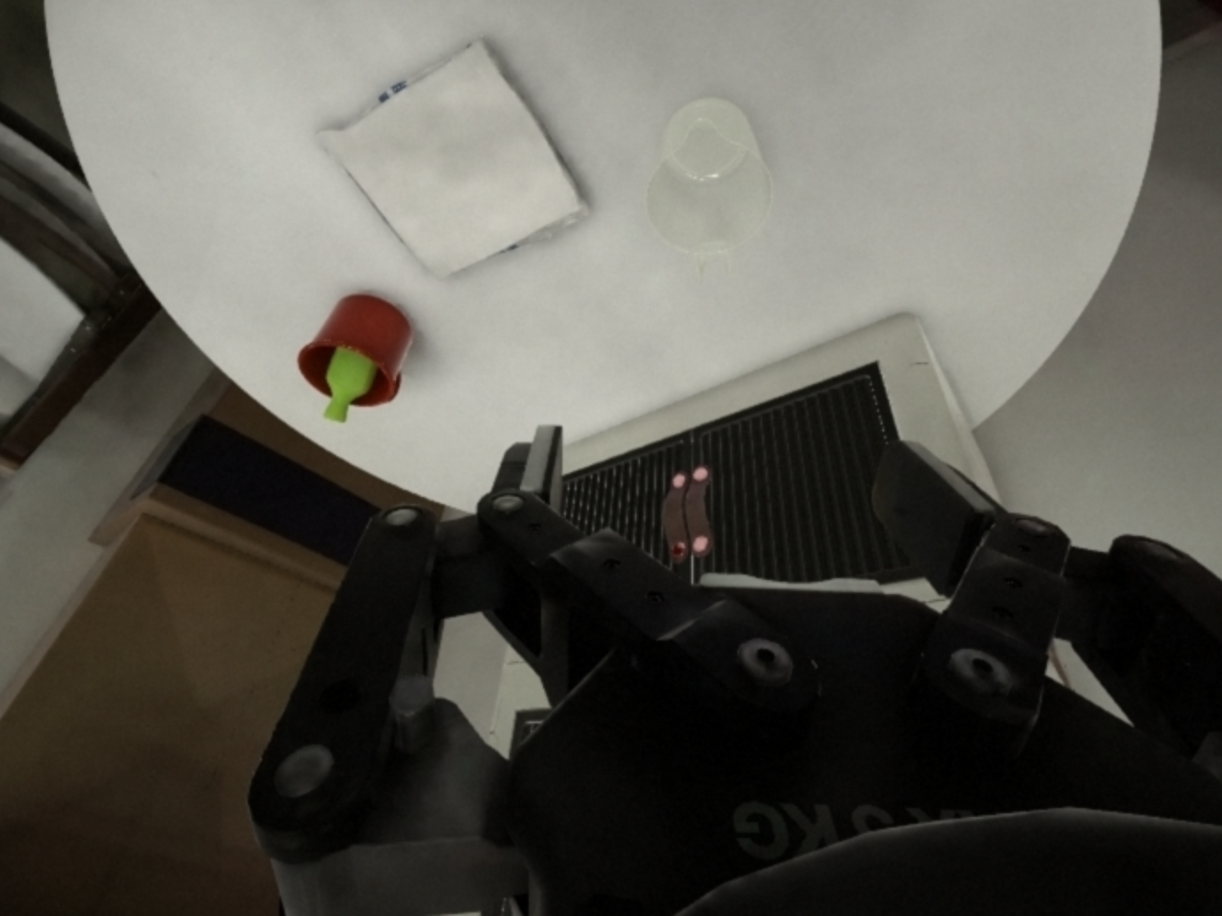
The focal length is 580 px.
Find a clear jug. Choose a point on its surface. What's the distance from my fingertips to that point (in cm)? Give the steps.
Where the fingertips would meet: pixel (712, 446), depth ≈ 16.9 cm
Clear jug: pixel (713, 161), depth ≈ 44.5 cm
Forward = object depth − fingertip depth = 44.5 − 16.9 = 27.6 cm
Right of the fingertips ≈ 5.3 cm
Down from the fingertips ≈ -20.0 cm
Straight-line distance = √(forward² + right² + down²) = √(27.6² + 5.3² + (-20.0)²) = 34.5 cm
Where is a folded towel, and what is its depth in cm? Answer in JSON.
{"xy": [504, 167], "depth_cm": 44.6}
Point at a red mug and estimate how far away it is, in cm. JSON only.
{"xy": [352, 317], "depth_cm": 55.5}
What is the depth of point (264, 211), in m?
0.522
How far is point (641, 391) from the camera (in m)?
0.659
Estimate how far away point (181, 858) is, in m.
0.872
